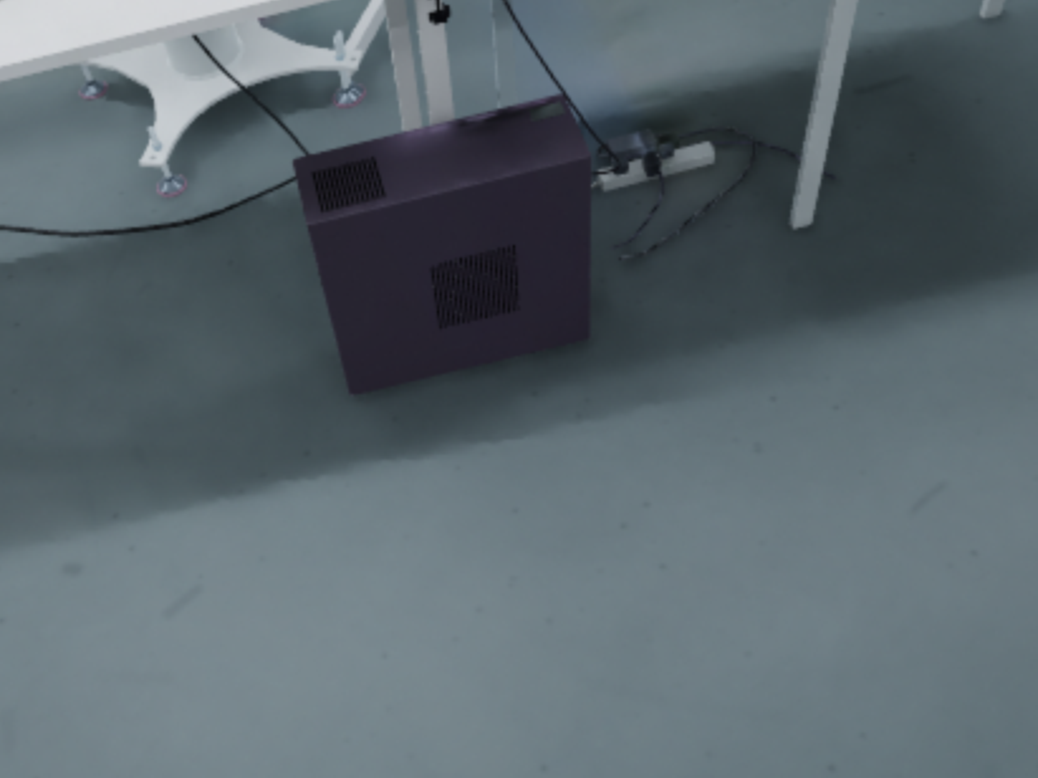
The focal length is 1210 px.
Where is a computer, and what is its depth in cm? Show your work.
Pixel: (402, 296)
Endpoints: (320, 278), (590, 212)
Apparent size = √((590 − 320)² + (278 − 212)²) = 278 px
Actual size ≈ 49.5 cm
Distance = focal length × actual size / apparent size = 1210 × 49.5 / 278 = 215.4 cm
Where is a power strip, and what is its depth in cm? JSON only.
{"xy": [703, 152], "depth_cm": 265.6}
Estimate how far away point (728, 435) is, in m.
2.26
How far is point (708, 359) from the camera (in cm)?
237.0
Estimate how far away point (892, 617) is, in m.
2.01
